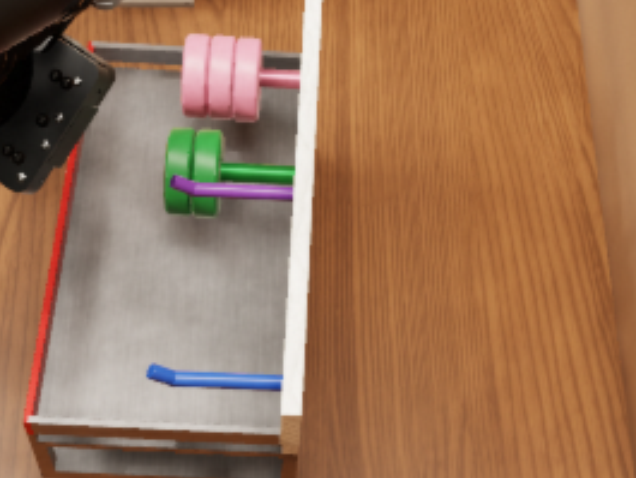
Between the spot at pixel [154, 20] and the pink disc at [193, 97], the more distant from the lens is the spot at pixel [154, 20].
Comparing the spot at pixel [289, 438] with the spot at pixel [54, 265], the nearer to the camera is the spot at pixel [289, 438].
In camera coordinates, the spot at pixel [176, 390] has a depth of 72.6cm.
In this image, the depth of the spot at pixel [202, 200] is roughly 71.9cm.
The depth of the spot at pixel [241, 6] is 96.2cm.
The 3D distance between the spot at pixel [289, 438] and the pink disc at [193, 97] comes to 25.2cm.
